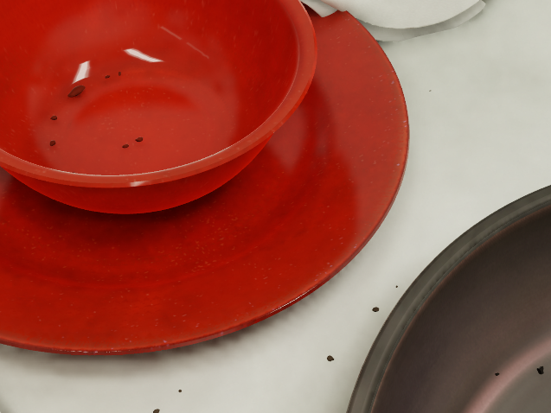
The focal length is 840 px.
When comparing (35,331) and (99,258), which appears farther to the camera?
(99,258)

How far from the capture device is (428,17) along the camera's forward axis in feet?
1.504

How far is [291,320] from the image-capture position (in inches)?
13.55

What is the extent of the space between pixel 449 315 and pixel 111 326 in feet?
0.413

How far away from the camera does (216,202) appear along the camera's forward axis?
0.378 metres

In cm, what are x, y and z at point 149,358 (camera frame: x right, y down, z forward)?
(-5.0, 6.0, 33.1)

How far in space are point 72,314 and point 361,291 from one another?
11.9 centimetres

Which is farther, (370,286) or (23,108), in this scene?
(23,108)

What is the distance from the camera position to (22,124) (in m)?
0.389

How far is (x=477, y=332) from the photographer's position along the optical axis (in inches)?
12.72

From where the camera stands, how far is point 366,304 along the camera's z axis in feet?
1.150

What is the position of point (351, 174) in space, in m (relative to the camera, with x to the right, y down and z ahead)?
(0.034, -0.014, 0.372)

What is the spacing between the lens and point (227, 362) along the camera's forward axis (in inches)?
13.03

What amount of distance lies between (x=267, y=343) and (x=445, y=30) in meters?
0.223

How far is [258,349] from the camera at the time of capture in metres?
0.335

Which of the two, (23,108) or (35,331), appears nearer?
(35,331)

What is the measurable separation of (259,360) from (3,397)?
9.9cm
